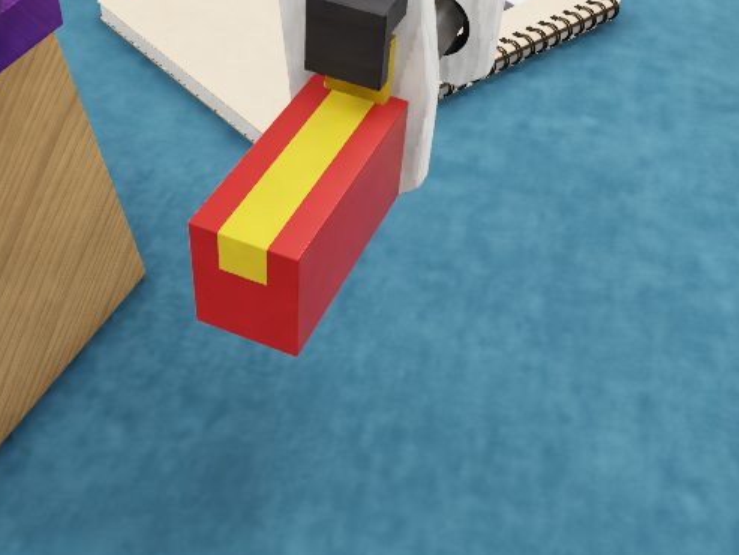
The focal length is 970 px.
- Does the camera see the red yellow block at (332,191) from a shorter distance than the spot at (540,93)? True or false?
- true
- Does the camera see the spot at (397,29) from a shorter distance than the spot at (640,485)? True or false?
- true
- please estimate depth for the spot at (173,413)
Say it as you would aloud.
- three hundred millimetres
- Guess how far the spot at (586,368) is from the lens. Say it as you would aloud.
- three hundred twenty-three millimetres
- Please report the distance between the lens and the spot at (78,282). Say it as you would aloud.
- two hundred ninety-seven millimetres
- Guess how far the spot at (177,395) is from the lens. Say it as you would aloud.
- three hundred five millimetres
- The spot at (397,29) and the red yellow block at (332,191): distance? Say it as you would aloud.
- twenty-seven millimetres
